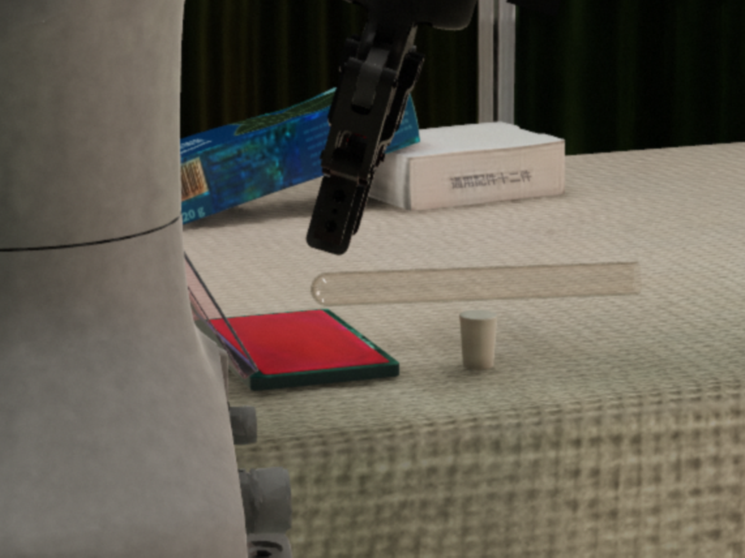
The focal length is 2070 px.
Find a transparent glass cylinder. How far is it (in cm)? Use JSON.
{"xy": [487, 286], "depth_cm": 120.5}
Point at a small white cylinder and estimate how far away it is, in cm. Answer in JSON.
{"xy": [476, 350], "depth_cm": 107.2}
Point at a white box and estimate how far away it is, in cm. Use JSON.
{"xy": [539, 158], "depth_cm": 151.2}
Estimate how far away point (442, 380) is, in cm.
106.1
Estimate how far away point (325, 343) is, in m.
1.098
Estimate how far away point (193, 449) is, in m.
0.674
